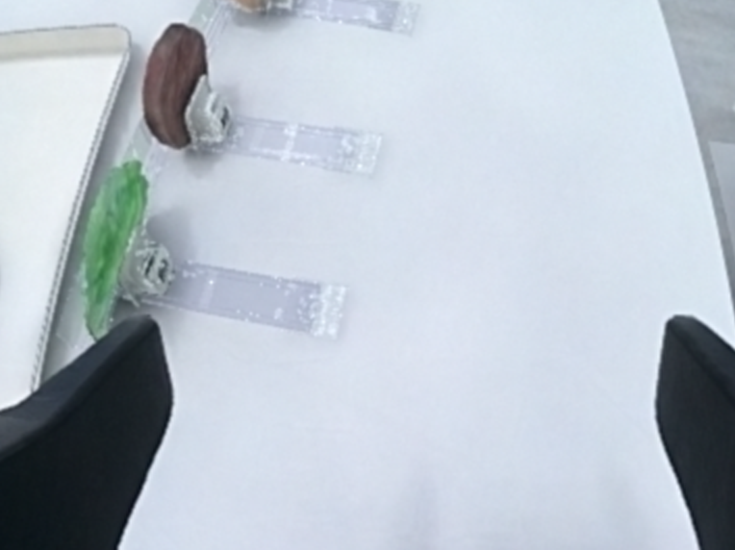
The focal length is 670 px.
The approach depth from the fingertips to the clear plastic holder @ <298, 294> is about 26 centimetres.
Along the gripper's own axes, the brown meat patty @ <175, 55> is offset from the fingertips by 17 centimetres left, 1 centimetre up and 32 centimetres forward.
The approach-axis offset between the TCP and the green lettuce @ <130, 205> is 25 centimetres.
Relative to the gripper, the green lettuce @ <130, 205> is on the left.
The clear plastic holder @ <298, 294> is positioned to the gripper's left.
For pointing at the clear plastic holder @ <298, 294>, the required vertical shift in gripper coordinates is down.
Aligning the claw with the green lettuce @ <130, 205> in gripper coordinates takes 18 centimetres left and 7 centimetres down.
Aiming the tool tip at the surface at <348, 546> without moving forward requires 5 centimetres left and 24 centimetres down.
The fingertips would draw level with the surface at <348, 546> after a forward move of 14 centimetres.
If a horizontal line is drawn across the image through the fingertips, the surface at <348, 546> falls below it.
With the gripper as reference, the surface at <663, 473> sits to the right.
